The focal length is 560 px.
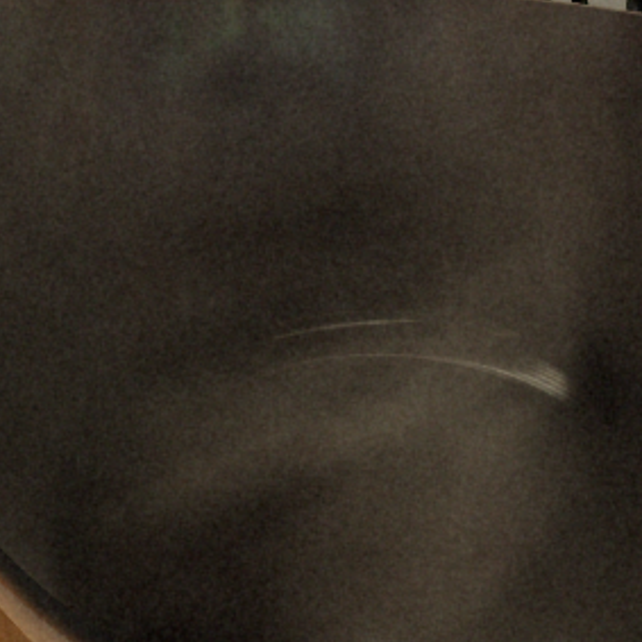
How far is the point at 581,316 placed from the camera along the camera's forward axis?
0.076 m

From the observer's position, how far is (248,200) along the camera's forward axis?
8.0 cm

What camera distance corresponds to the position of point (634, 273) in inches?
2.63

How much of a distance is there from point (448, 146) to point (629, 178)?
0.027 m

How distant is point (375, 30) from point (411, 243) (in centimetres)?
3.3

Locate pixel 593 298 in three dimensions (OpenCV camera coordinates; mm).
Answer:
(39, -4, 73)

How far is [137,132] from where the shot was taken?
2.59 inches

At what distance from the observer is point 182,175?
0.238 feet

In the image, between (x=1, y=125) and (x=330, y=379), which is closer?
(x=1, y=125)

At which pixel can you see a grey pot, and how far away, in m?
(307, 355), 0.088 m

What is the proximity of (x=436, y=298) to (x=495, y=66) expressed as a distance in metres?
0.038

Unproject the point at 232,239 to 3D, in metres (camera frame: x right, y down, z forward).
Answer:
(-0.013, -0.012, 0.081)

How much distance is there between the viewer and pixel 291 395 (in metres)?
0.080

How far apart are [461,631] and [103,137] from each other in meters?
0.066

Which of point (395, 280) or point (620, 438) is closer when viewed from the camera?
point (620, 438)

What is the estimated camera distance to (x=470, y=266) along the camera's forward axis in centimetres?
8.5

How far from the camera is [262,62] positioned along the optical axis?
72mm
